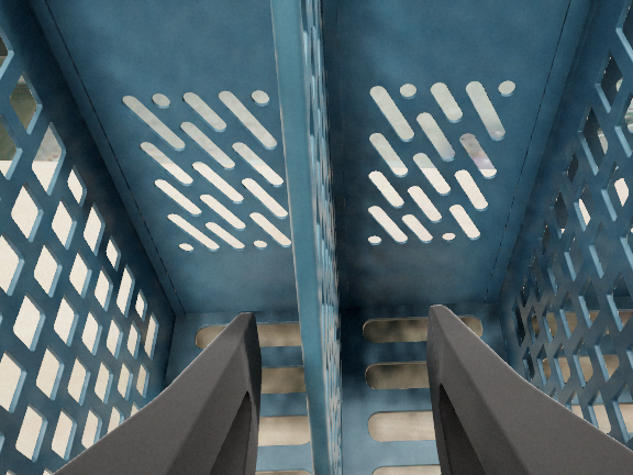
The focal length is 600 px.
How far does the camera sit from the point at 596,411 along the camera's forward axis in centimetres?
26.2

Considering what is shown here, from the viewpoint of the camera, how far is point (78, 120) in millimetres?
202

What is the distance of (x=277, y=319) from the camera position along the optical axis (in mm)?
299

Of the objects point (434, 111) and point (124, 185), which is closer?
point (434, 111)

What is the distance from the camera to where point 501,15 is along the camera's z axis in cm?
17.5

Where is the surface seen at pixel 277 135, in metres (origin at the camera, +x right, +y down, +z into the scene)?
(-0.014, -0.036, 0.212)

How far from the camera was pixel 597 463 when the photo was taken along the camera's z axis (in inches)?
2.34

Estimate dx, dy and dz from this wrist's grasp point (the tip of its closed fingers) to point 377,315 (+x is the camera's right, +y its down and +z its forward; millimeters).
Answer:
(25, 20, 181)

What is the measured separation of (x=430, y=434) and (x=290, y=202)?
0.208m

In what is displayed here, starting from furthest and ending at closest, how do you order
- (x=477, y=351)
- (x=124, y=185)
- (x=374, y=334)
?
1. (x=374, y=334)
2. (x=124, y=185)
3. (x=477, y=351)

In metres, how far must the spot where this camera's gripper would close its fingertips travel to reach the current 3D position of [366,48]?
0.103

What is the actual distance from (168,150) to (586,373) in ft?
0.692

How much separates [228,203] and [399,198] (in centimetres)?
13.8

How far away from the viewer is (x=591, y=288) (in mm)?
288

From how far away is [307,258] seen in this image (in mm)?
88

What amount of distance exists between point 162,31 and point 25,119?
4.580 feet

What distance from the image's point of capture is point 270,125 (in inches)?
8.20

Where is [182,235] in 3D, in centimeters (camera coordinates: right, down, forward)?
(-5.7, -0.1, 25.6)

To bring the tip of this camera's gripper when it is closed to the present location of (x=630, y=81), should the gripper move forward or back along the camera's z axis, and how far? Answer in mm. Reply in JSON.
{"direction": "forward", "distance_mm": 33}

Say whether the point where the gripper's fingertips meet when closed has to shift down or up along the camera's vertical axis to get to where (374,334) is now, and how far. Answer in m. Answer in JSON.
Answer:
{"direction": "down", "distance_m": 0.029}

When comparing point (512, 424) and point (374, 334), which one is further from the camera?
point (374, 334)

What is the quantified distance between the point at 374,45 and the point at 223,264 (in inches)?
5.06

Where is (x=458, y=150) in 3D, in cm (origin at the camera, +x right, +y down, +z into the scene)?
(5.2, -3.2, 21.7)

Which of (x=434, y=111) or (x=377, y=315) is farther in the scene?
(x=377, y=315)

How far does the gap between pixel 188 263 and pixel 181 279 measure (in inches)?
0.55

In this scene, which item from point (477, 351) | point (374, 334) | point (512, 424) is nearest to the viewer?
point (512, 424)

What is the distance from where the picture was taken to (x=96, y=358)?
0.687ft
